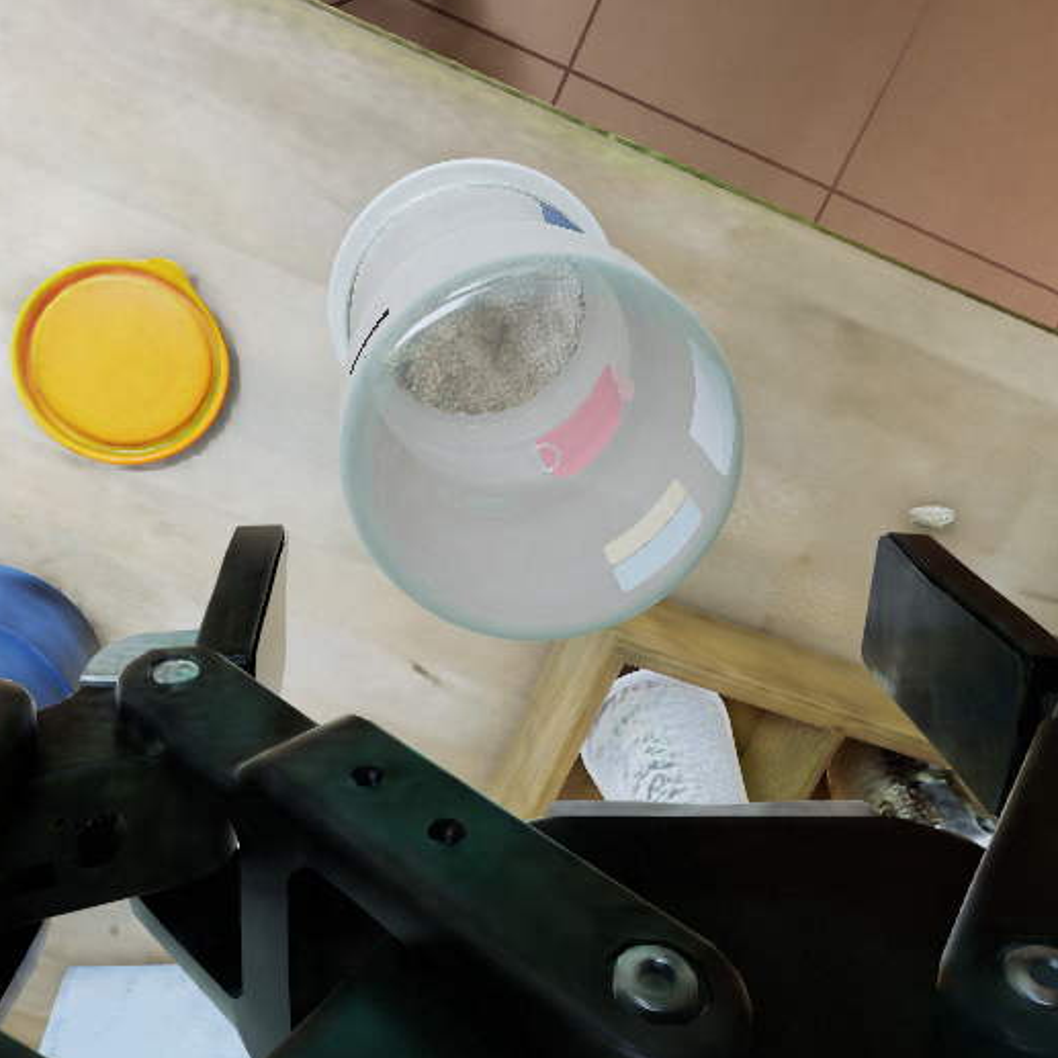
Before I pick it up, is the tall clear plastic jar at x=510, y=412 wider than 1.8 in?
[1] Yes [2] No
[1] Yes
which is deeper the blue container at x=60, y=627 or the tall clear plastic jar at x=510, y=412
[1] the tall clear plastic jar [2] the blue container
[2] the blue container
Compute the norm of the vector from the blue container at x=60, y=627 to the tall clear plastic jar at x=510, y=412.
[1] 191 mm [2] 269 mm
[2] 269 mm
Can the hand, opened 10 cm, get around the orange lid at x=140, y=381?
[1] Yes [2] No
[1] Yes
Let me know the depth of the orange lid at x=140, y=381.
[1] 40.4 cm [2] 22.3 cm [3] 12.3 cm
[1] 40.4 cm
